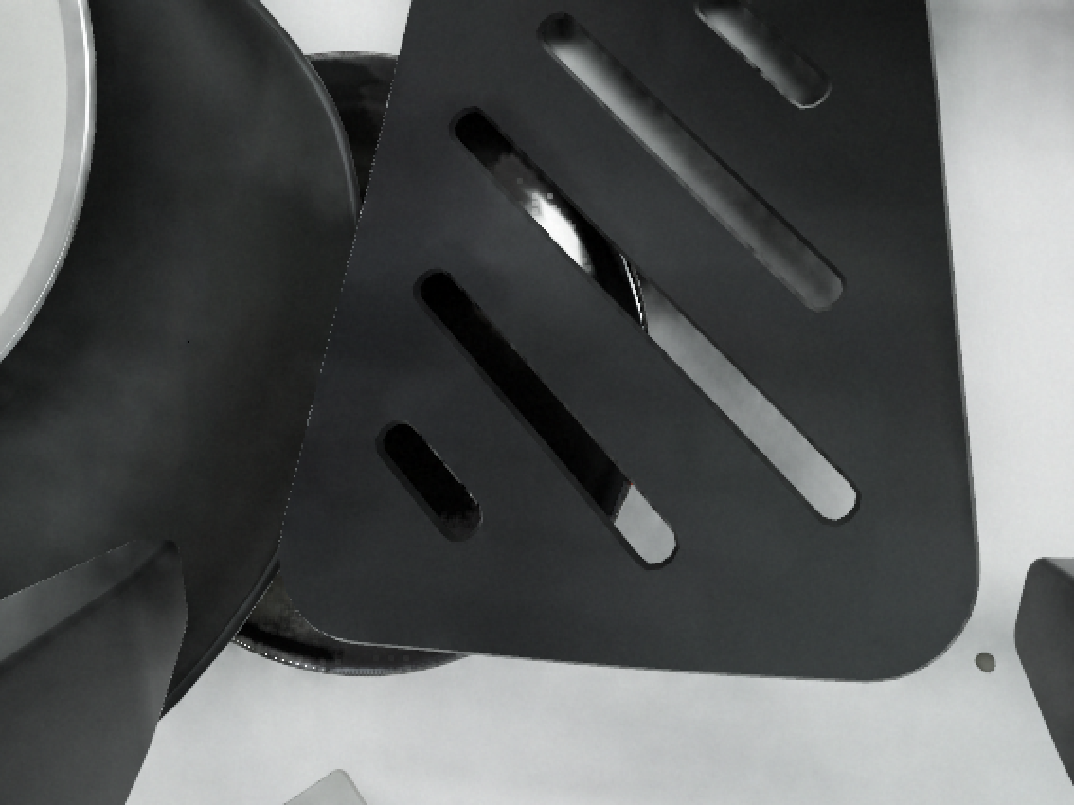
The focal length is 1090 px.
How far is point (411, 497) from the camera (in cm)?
12.7
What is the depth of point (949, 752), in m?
0.151
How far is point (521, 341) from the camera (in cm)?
13.0
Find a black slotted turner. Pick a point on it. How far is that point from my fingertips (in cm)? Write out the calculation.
Where the fingertips would meet: pixel (594, 596), depth ≈ 11.3 cm
Black slotted turner: pixel (870, 374), depth ≈ 11.9 cm
Ahead = object depth - fingertip depth = 11.9 - 11.3 = 0.6 cm
Right of the fingertips ≈ 3.1 cm
Down from the fingertips ≈ -2.4 cm
Total distance = √(ahead² + right² + down²) = √(0.6² + 3.1² + (-2.4)²) = 4.0 cm
